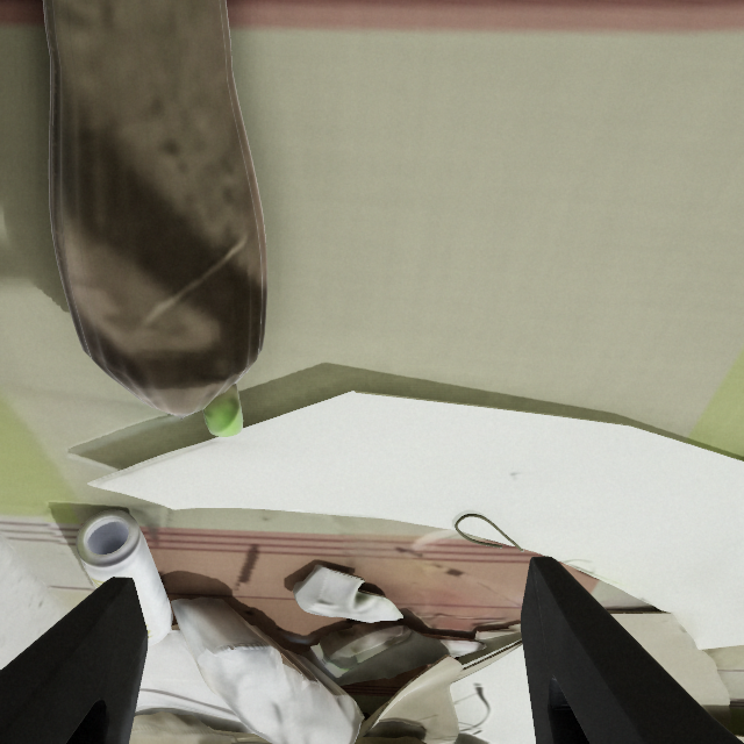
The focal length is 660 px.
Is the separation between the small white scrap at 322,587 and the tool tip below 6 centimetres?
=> No
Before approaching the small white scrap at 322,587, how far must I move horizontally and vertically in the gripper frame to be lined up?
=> 1.1 centimetres to the left, 10.4 centimetres down
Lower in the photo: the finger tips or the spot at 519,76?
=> The finger tips
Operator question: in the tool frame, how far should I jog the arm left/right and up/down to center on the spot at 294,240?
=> 0.9 centimetres to the left, 3.2 centimetres up
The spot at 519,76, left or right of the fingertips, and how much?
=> 2.9 centimetres to the right
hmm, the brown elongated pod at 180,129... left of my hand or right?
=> Left
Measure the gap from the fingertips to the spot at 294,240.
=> About 6.8 centimetres
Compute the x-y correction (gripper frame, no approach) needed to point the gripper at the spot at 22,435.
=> 9.0 centimetres to the left, 3.2 centimetres down
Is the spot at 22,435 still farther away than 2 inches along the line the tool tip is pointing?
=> Yes
